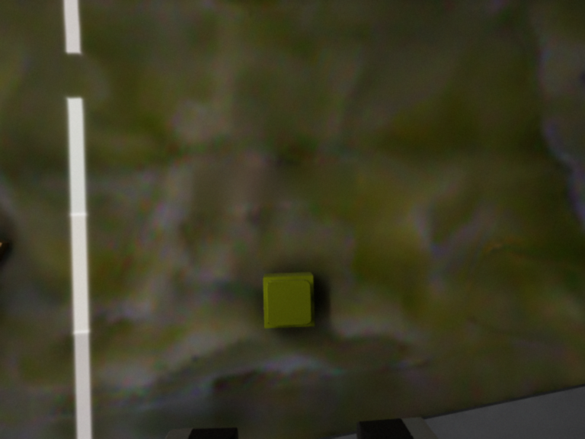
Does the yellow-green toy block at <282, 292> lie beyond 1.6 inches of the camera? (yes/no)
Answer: Yes
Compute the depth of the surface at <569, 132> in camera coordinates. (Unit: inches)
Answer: 4.7 inches
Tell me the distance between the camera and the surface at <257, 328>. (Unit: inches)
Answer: 4.5 inches
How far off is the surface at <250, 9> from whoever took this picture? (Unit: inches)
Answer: 4.7 inches
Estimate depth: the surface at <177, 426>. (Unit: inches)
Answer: 4.4 inches
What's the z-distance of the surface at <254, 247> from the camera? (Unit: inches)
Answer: 4.5 inches
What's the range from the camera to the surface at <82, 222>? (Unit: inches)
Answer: 4.5 inches
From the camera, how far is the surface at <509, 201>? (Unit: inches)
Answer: 4.7 inches
